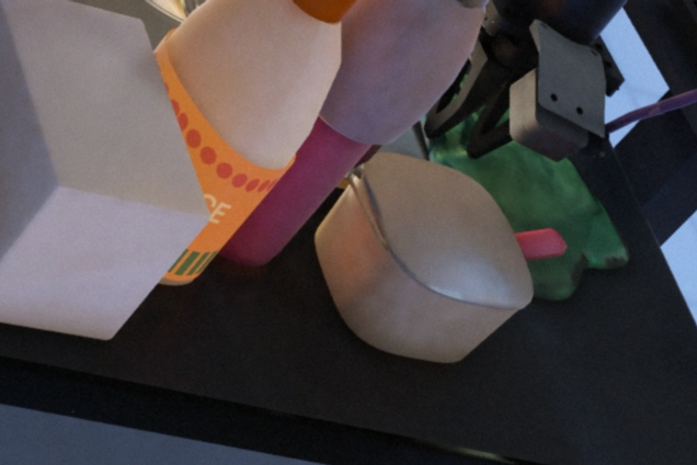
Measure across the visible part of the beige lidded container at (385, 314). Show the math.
Actual size ≈ 11.1 cm
Opposite edges: (324, 219), (469, 352)
Size in the image = sqrt((469 - 324)^2 + (352 - 219)^2) = 197 px
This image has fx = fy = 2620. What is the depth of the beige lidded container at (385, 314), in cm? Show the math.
Distance = focal length * actual size / size in the image = 2620 * 11.1 / 197 = 147.6 cm
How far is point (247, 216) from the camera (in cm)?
136.1
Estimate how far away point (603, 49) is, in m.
1.595
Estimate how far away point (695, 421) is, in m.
1.606
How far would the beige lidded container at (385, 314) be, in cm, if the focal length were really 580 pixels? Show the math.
Distance = focal length * actual size / size in the image = 580 * 11.1 / 197 = 32.7 cm
